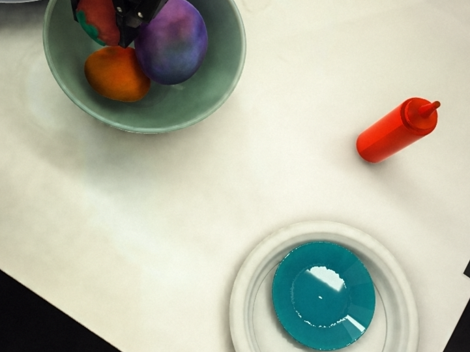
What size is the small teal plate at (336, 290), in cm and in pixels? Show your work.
True size ≈ 9.9 cm
Opposite edges: (323, 241), (323, 350)
Apparent size = 350 - 241 = 109 px
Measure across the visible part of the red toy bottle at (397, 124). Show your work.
True size ≈ 3.5 cm
Opposite edges: (389, 111), (409, 145)
Apparent size = sqrt((409 - 389)^2 + (145 - 111)^2) = 39 px
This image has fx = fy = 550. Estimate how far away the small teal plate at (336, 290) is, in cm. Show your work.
Distance from the camera = focal length * true size / apparent size = 550 * 9.9 / 109 = 50.0 cm
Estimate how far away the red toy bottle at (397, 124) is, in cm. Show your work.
Distance from the camera = focal length * true size / apparent size = 550 * 3.5 / 39 = 49.4 cm
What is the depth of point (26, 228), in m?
0.489
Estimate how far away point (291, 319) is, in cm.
49.4
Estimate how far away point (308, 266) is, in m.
0.510
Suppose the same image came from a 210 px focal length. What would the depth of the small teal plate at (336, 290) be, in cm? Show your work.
Distance from the camera = focal length * true size / apparent size = 210 * 9.9 / 109 = 19.1 cm
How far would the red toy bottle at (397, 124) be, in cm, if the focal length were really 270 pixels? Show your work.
Distance from the camera = focal length * true size / apparent size = 270 * 3.5 / 39 = 24.2 cm
